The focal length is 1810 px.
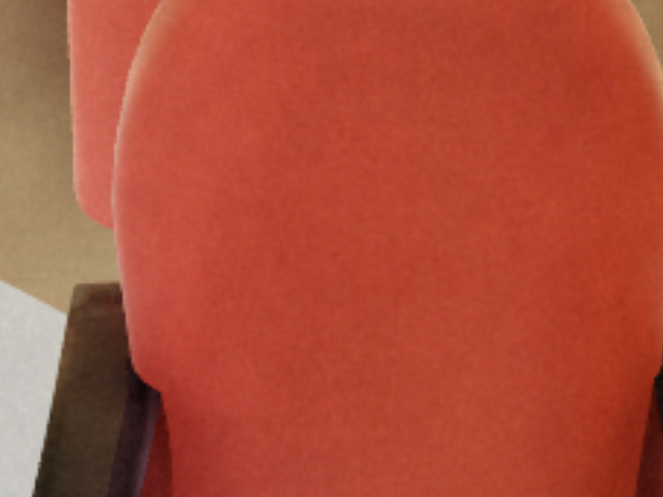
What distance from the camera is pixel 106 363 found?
0.13 meters

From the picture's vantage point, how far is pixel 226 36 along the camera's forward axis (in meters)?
0.11

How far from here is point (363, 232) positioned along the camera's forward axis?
0.374 ft

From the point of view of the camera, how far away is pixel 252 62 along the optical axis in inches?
4.24

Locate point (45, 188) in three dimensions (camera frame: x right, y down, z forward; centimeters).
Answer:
(-3.6, -0.8, 23.0)

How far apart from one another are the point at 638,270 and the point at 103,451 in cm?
3.8

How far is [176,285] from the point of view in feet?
0.39

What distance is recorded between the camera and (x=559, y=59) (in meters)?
0.11

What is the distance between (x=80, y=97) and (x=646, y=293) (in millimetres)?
85

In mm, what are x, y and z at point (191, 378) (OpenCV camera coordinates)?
(-10, 9, 126)

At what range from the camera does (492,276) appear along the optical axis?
0.382 ft

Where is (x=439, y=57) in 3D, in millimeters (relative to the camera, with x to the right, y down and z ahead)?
(6, -11, 107)

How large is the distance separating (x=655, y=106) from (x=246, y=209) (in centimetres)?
2.6

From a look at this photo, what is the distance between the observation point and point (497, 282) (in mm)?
117

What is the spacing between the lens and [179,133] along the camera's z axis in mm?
111
